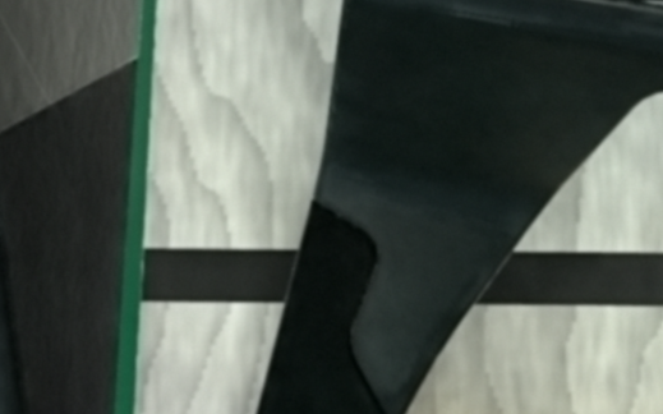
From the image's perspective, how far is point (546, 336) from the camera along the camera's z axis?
0.548 feet

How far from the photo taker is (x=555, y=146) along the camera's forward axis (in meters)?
0.102

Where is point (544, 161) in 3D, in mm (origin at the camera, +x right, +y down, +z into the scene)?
(14, -3, 104)

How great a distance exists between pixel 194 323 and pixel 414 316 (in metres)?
0.061

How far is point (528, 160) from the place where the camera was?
0.341 feet

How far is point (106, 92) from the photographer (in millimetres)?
141

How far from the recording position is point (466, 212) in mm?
110

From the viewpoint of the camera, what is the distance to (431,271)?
0.368 feet

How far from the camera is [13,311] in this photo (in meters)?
0.121

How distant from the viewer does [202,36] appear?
0.178m

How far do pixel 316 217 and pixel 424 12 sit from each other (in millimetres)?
24

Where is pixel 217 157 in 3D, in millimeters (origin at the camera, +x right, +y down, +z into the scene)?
(-12, -5, 175)

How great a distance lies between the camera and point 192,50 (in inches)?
7.02

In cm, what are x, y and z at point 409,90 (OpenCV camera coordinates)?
(0.5, -0.7, 10.0)
